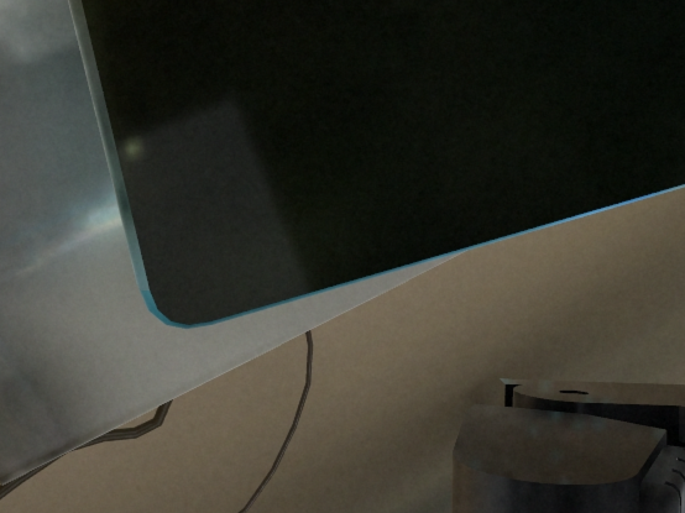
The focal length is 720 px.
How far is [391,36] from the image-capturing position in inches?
4.59

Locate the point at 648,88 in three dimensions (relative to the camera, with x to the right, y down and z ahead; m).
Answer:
(0.062, -0.034, 0.143)

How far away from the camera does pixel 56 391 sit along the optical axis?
0.148 m

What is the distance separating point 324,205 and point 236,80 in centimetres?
2.6

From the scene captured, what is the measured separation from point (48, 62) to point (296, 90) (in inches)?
1.79

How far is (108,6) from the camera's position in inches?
3.87

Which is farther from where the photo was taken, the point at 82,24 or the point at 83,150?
the point at 83,150

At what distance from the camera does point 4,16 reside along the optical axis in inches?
4.69

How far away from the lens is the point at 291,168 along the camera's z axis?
11.8 centimetres

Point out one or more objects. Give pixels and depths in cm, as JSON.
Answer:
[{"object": "thin dark cord", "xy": [291, 434], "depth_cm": 24.9}]

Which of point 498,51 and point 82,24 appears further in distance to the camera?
point 498,51

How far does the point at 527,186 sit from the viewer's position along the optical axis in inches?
5.49

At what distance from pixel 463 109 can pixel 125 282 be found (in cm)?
7.5

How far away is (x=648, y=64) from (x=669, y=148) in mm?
21

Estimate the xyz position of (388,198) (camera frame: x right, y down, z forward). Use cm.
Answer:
(0.8, -1.0, 12.7)

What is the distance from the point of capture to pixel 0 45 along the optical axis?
120 mm

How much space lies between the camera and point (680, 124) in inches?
5.92

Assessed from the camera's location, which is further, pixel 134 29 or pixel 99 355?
pixel 99 355
